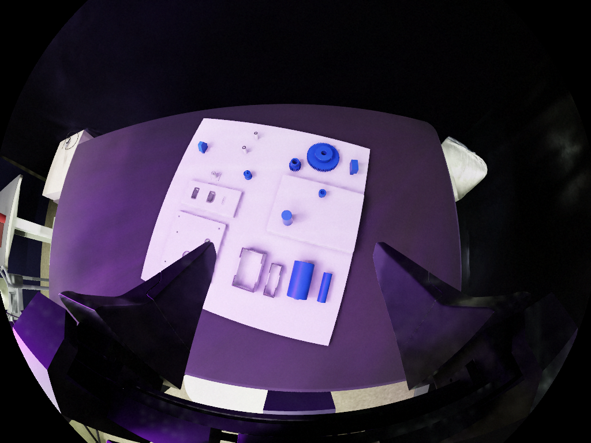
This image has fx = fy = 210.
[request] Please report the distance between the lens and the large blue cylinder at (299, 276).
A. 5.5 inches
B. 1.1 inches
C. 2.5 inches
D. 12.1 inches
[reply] D
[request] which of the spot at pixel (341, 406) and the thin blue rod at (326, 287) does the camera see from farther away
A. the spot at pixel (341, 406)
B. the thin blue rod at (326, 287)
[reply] A
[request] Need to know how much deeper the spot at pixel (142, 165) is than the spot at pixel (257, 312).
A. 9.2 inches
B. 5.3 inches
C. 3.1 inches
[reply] C
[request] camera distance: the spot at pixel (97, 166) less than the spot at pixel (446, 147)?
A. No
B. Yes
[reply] B
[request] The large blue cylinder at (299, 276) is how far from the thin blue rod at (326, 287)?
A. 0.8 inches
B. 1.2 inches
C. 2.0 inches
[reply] C
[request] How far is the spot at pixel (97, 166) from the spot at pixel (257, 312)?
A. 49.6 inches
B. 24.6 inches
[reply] B
